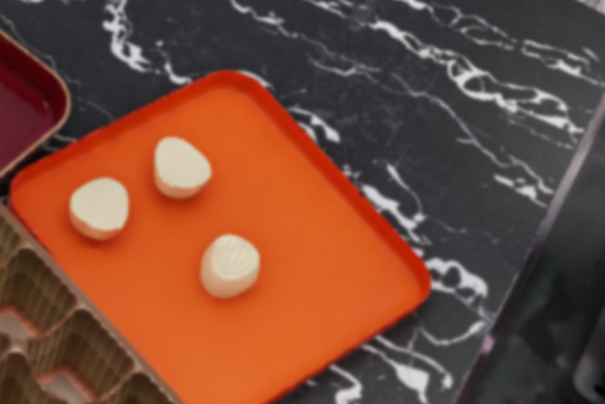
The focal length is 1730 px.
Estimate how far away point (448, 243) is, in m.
1.01
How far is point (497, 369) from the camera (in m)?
0.97
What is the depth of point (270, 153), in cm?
102.7
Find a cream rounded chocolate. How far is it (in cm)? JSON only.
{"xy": [183, 176], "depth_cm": 97.8}
